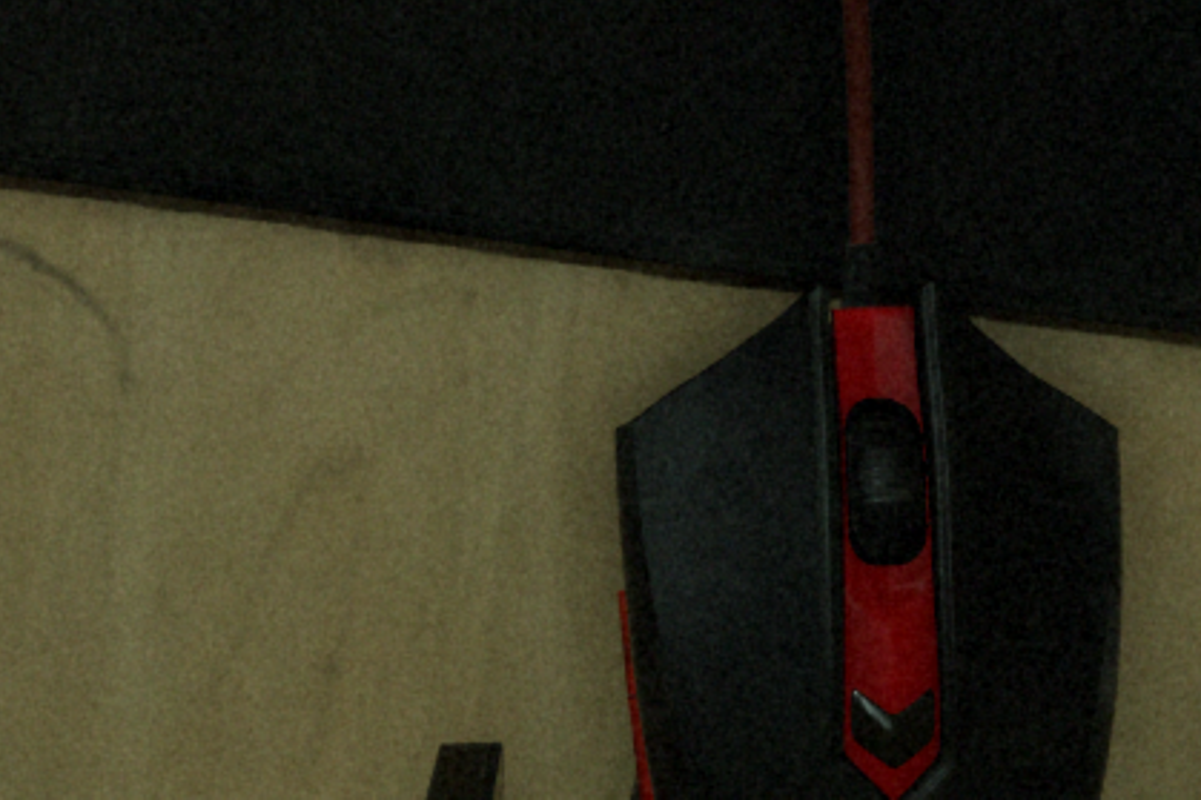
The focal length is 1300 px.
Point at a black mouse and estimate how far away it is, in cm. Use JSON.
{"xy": [953, 526], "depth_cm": 16.4}
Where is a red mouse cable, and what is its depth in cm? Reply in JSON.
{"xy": [855, 64], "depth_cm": 17.4}
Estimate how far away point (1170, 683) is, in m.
0.20
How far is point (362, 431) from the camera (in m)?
0.19
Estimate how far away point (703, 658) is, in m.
0.17
